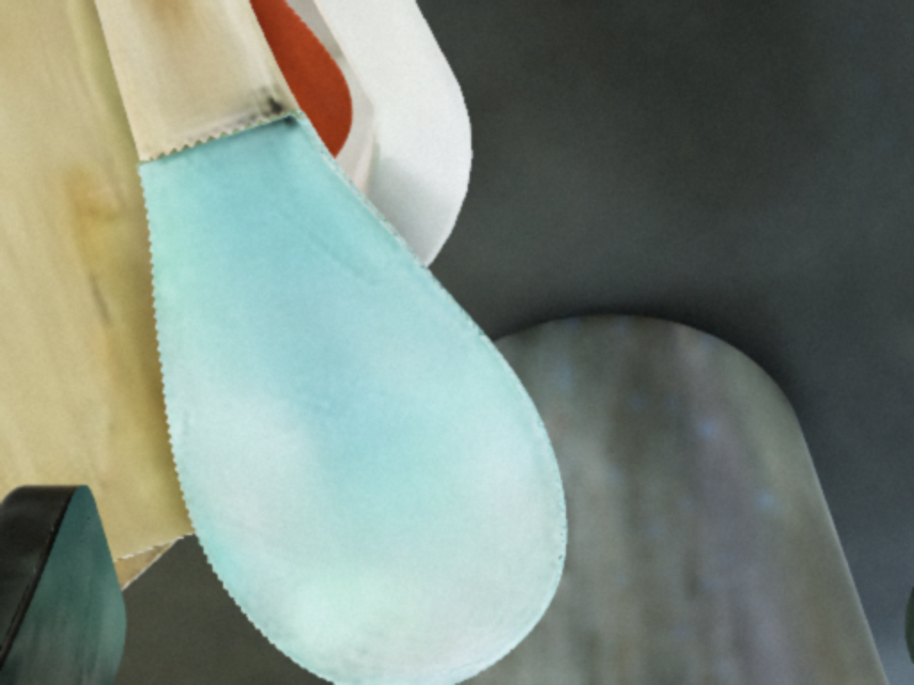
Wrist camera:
How far past the fingertips, in the pointing direction, is point column 768, row 170 (inches)? Use a full sentence.
For the fingertips to be even with point column 768, row 170, the arm must advance 6.9 in.
The teal utensil near column 379, row 553 - right of the hand or not? Return a boolean.
false
Fingertips to point column 518, row 594: how far (inches)? Use a full sentence.
The distance separating point column 518, row 594 from the fingertips is 2.7 in.
What direction, left or right, puts the gripper in line with point column 788, row 393? Use a full sentence.
For alignment with point column 788, row 393, the direction of travel is right.
